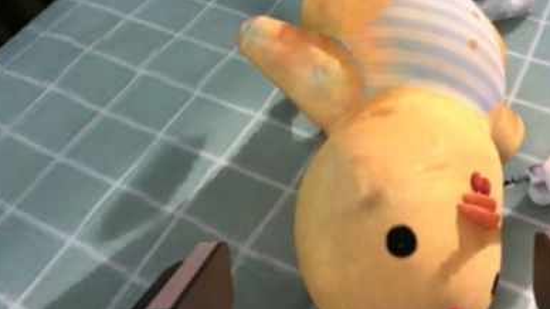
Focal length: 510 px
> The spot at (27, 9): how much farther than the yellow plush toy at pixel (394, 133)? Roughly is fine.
48 cm
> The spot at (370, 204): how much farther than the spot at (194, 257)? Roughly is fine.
4 cm
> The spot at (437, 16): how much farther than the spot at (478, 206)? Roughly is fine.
4 cm
